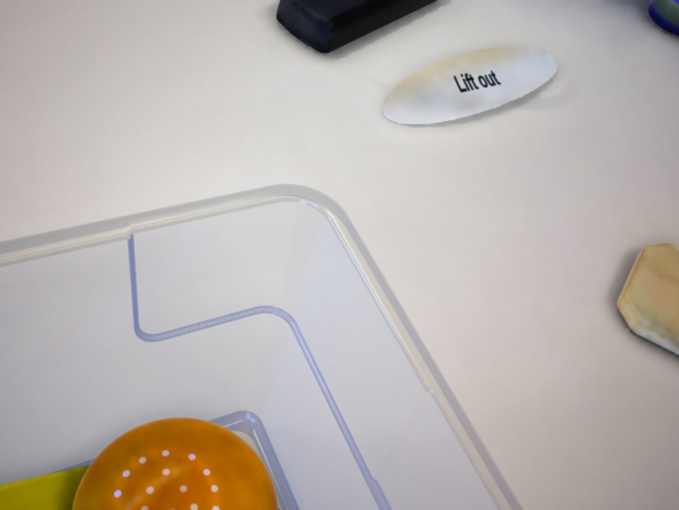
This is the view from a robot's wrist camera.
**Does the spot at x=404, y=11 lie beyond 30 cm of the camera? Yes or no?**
yes

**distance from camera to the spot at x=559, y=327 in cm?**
38.4 cm

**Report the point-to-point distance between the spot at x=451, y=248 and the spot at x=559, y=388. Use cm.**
9.1 cm

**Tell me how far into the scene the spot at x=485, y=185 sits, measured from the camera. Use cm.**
44.1 cm

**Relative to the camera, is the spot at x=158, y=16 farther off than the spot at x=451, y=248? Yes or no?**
yes

